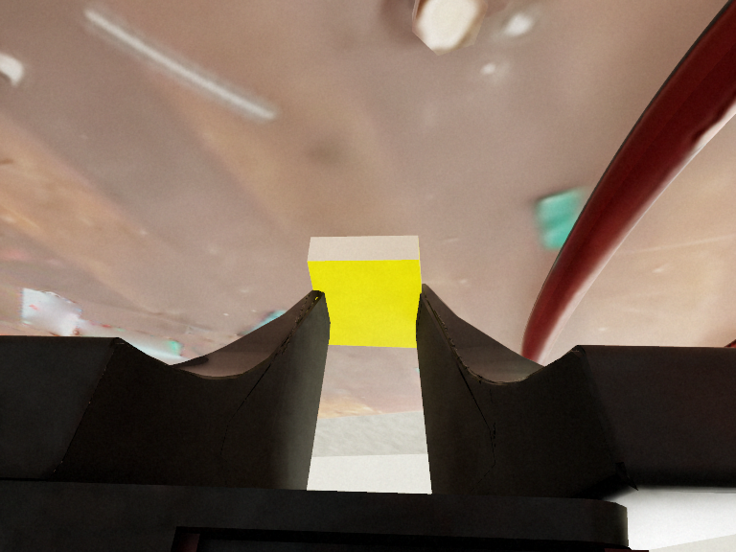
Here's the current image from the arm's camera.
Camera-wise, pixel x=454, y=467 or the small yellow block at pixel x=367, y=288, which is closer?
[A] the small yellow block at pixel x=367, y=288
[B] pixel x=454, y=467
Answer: B
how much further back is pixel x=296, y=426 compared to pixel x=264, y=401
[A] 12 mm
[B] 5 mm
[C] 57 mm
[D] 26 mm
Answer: D
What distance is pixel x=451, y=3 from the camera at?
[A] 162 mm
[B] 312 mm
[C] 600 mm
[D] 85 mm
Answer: D
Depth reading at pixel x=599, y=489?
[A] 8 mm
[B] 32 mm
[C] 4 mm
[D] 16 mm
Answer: B
